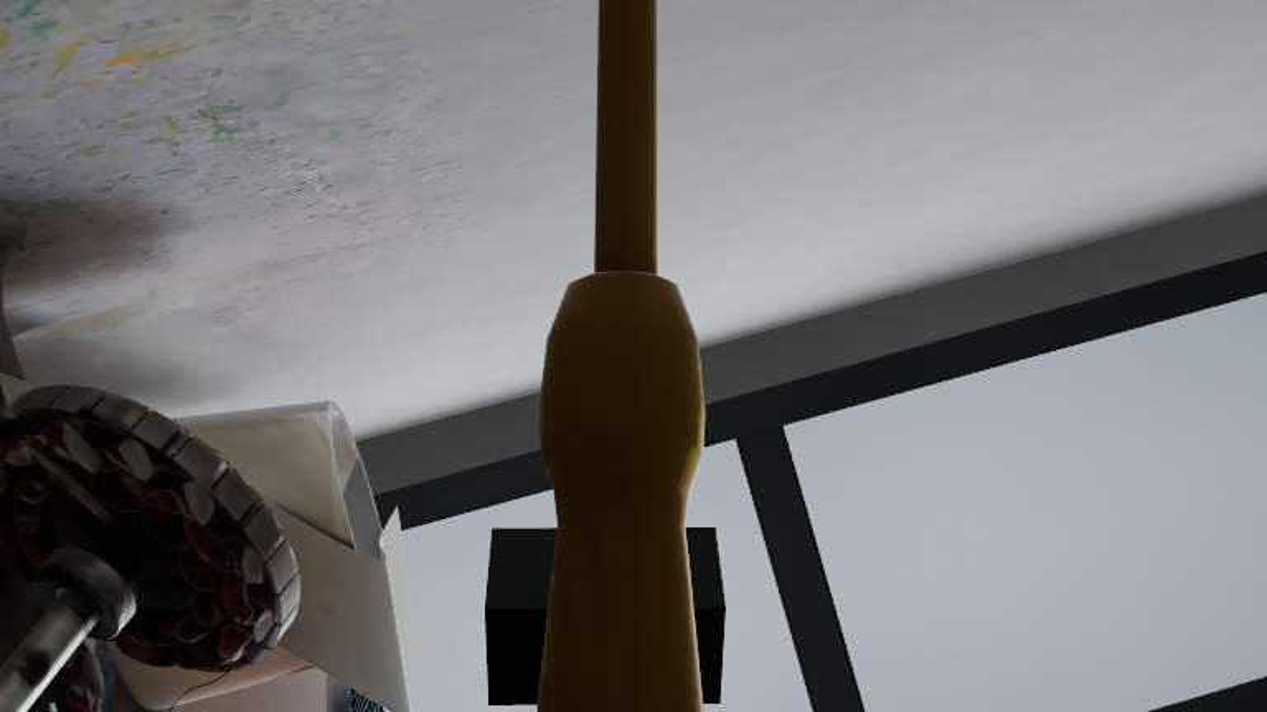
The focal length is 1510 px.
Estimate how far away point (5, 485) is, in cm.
52.2
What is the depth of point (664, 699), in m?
0.147
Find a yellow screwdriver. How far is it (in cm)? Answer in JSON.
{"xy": [619, 337], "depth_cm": 15.0}
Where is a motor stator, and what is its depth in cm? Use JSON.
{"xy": [124, 559], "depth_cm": 51.6}
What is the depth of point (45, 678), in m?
0.485
